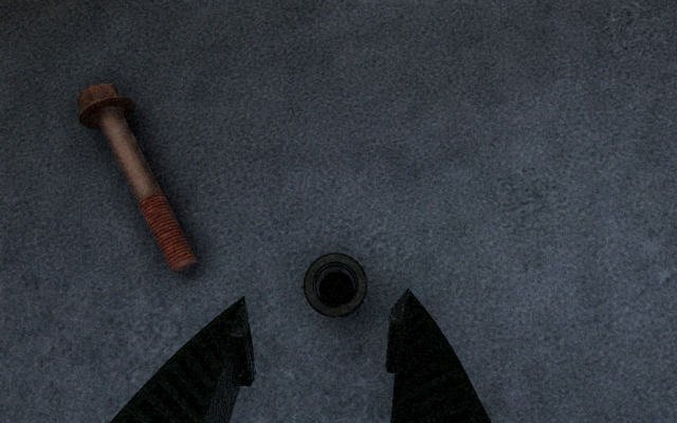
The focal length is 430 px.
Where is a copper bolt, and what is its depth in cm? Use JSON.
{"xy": [127, 152], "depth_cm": 15.4}
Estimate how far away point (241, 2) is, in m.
0.18
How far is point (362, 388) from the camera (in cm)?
14.8
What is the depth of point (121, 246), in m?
0.16
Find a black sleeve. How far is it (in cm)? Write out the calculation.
Position in the image: (313, 293)
Endpoints: (312, 262), (358, 308)
Span in pixels = sqrt((358 - 312)^2 + (308 - 262)^2) = 65 px
Real span ≈ 1.8 cm
Depth = focal length * real span / span in pixels = 430 * 1.8 / 65 = 11.9 cm
